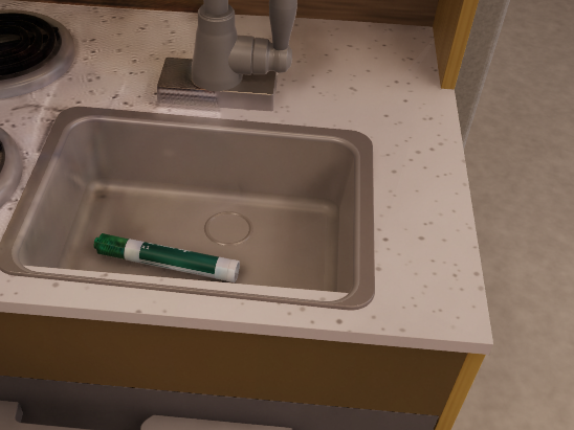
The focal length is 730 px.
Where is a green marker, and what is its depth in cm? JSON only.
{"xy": [141, 248], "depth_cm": 57.4}
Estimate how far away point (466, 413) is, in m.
1.128
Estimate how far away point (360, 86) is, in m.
0.636
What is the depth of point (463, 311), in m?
0.473
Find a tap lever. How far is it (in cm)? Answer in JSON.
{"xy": [280, 41], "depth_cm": 57.7}
